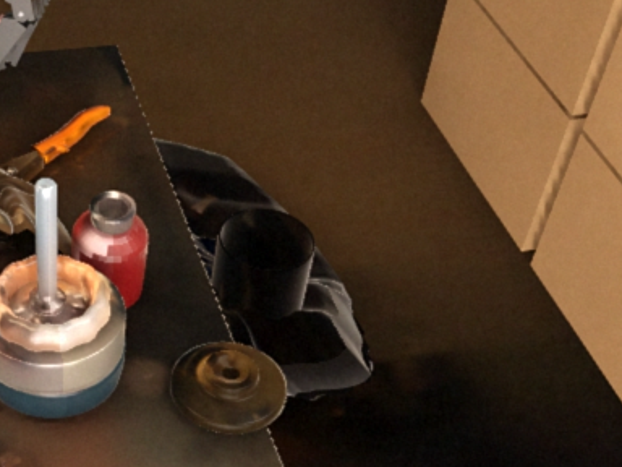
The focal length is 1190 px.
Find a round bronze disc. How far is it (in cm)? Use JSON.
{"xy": [251, 391], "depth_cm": 93.0}
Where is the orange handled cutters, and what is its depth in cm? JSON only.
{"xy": [25, 167], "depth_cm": 111.5}
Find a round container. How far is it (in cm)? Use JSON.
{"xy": [42, 354], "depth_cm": 87.2}
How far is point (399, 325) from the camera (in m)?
2.106
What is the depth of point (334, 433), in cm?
191.8
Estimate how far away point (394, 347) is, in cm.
206.6
